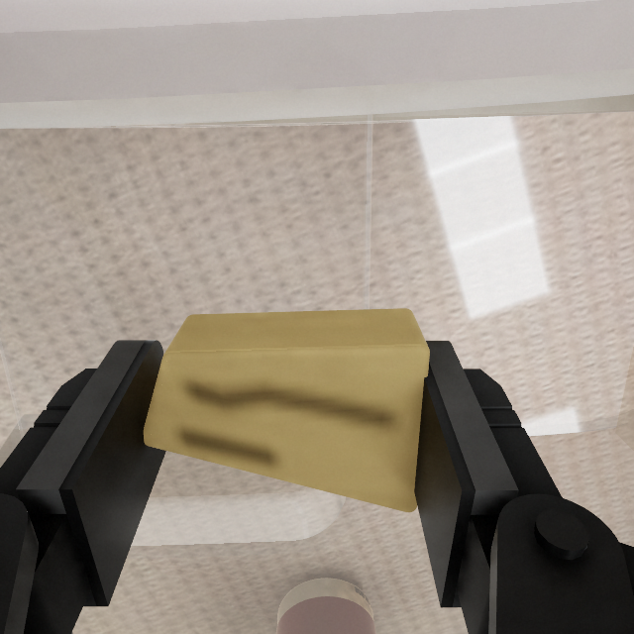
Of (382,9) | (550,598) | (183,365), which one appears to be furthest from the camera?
(183,365)

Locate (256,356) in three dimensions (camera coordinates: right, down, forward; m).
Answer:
(-0.009, 0.006, 0.079)

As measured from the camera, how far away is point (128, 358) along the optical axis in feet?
0.279

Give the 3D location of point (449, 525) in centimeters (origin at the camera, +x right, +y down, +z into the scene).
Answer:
(1.7, 2.6, 6.6)

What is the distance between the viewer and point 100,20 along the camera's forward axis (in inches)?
0.66

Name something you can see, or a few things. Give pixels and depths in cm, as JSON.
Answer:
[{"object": "yellow block", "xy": [364, 422], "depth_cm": 8.3}]

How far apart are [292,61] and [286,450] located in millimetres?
74

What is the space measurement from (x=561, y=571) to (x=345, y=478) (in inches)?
1.66

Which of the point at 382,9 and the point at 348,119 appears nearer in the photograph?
the point at 382,9

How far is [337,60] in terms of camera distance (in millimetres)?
18

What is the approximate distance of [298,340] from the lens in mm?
81

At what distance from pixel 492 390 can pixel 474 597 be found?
33 millimetres

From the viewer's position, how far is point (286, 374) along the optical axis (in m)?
0.080

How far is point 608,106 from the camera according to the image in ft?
0.301

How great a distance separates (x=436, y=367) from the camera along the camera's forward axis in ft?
0.271

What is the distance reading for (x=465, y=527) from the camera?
6.3cm

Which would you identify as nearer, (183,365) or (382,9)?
(382,9)
